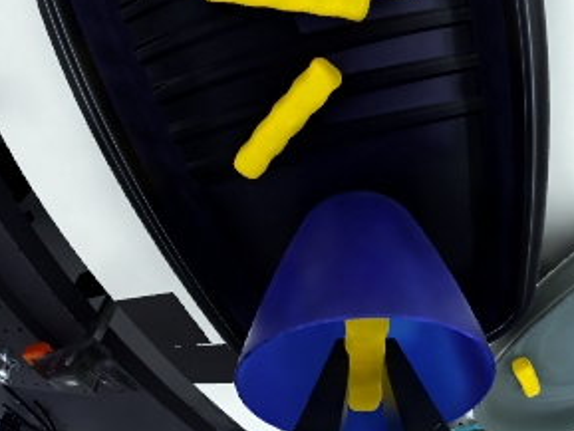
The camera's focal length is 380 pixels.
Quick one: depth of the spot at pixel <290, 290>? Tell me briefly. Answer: That's 10.0 cm.
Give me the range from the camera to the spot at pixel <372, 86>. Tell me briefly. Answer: It's roughly 12.6 cm from the lens.
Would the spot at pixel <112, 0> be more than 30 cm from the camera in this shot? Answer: no
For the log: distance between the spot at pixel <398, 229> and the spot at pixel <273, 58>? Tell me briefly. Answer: approx 7.2 cm
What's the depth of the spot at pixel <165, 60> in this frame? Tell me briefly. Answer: I'd say 13.1 cm.
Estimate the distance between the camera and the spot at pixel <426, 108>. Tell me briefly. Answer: It's roughly 12.9 cm from the lens.
